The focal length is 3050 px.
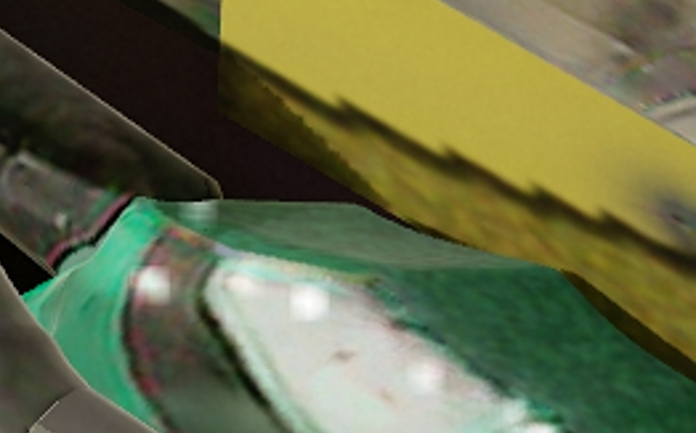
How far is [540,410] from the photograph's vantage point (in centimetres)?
52.7

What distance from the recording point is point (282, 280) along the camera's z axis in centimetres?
53.3

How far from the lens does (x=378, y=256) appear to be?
54.8cm

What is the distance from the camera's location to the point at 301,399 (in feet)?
1.708

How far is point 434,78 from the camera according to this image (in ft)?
1.795

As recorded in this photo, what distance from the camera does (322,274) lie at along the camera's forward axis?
1.754 ft

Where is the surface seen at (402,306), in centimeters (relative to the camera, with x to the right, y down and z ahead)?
(1.0, 1.6, 53.3)

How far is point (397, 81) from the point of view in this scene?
1.822 feet

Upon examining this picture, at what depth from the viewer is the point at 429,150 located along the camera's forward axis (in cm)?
56.8

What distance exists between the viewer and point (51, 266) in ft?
1.843

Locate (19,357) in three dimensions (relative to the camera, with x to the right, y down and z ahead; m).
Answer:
(-0.050, 0.022, 0.468)

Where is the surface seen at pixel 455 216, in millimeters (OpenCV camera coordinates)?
(21, 0, 583)
